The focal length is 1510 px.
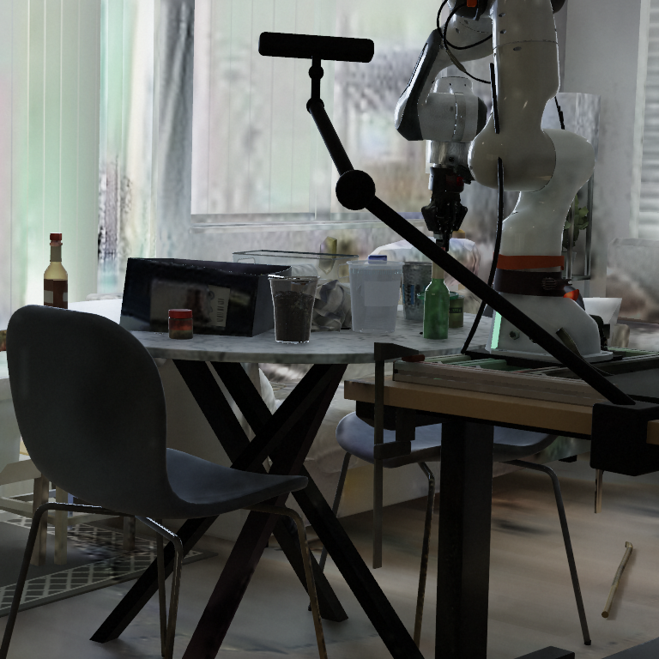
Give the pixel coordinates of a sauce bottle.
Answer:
(53,281)

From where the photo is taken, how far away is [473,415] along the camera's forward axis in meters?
2.33

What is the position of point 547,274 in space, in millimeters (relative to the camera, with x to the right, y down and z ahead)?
(371, -94, 2562)

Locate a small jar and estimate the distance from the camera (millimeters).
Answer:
(179, 332), 2784 millimeters

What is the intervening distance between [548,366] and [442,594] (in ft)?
1.66

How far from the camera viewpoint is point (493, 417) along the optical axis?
7.556 feet

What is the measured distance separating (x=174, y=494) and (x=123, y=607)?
749mm

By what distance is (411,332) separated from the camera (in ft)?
9.90

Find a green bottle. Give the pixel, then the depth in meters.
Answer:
(441, 293), 2.887 meters

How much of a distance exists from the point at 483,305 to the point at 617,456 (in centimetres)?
48.5

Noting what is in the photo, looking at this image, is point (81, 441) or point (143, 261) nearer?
point (81, 441)

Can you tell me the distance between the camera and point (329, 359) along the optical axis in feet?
8.72

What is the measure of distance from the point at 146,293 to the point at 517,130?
81.1 centimetres

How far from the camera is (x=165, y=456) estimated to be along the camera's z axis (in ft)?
8.65

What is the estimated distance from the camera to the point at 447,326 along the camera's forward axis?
290.7 cm

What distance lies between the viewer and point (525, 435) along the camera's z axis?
11.504ft

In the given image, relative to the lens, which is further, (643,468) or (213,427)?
(213,427)

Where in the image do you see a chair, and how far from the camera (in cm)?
(63, 366), 269.4 cm

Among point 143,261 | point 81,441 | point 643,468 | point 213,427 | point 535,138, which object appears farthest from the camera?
point 213,427

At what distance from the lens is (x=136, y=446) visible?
2.64m

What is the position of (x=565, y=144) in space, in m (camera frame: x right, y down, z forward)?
(0.403, -0.315, 2.572)
